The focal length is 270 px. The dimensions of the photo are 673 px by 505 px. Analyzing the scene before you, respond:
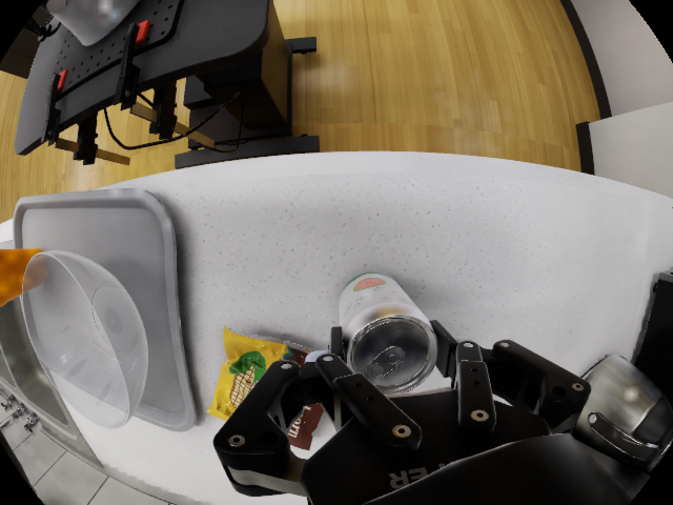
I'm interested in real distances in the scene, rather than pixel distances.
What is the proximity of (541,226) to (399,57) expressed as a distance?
1.126 metres

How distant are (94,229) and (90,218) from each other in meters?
0.015

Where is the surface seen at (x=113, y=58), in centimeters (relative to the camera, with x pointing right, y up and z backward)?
(-31.2, 27.1, -20.4)

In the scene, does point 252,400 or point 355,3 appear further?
point 355,3

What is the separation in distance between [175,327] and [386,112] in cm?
108.9

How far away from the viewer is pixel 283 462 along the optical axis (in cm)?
6.1

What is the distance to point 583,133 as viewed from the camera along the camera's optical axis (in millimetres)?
943

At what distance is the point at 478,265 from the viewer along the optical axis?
0.236 meters

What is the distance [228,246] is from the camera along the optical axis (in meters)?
0.232

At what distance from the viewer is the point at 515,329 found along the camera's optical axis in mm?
248

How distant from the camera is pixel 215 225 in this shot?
22.9cm

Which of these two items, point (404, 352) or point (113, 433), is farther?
point (113, 433)

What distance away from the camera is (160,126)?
294 mm

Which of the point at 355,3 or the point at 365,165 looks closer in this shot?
the point at 365,165

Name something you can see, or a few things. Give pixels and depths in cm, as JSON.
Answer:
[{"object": "translucent plastic bowl", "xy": [63, 330], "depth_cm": 20.5}]

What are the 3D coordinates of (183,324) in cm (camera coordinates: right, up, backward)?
(-16.3, -7.7, -24.3)

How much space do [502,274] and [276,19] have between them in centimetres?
92.8

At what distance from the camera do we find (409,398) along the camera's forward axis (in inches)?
3.41
